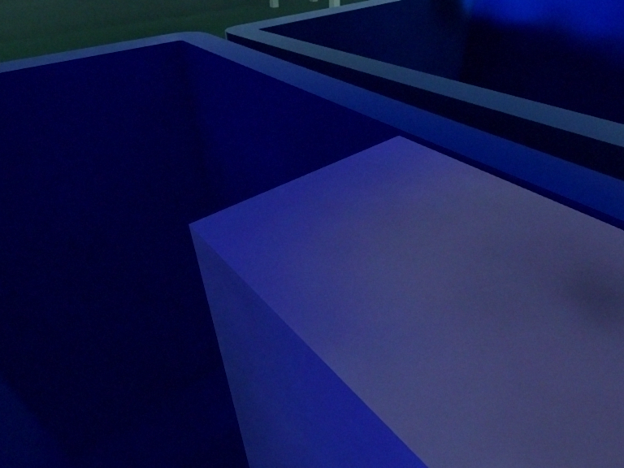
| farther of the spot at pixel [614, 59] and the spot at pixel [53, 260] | The spot at pixel [614, 59] |
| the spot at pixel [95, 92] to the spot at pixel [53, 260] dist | 14.2 cm |
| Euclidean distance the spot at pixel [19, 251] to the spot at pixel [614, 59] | 64.4 cm |
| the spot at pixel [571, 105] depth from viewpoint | 53.9 cm |
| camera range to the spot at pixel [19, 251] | 31.8 cm |
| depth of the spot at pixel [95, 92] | 29.9 cm |
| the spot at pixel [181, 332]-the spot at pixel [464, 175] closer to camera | The spot at pixel [464, 175] |
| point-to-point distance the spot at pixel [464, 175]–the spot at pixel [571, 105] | 50.1 cm |
